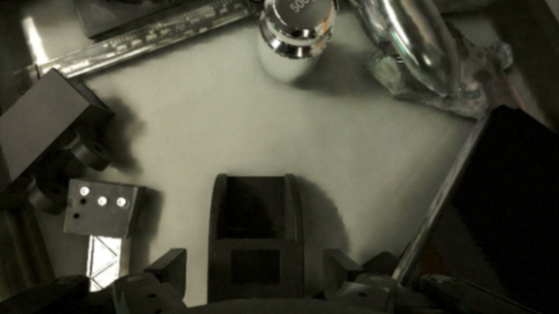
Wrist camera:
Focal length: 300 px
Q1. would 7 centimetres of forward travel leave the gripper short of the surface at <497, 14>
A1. No.

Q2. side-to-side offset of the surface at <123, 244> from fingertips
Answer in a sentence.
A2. Lining my fingers up with the surface at <123, 244> takes a sideways move of 7.4 centimetres to the left.

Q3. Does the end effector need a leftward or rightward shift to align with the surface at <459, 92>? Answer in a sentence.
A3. The lateral correction needed for the surface at <459, 92> is to the right.

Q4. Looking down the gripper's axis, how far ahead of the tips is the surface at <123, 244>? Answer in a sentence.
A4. The along-axis distance from the fingertips to the surface at <123, 244> works out to 2.0 centimetres.

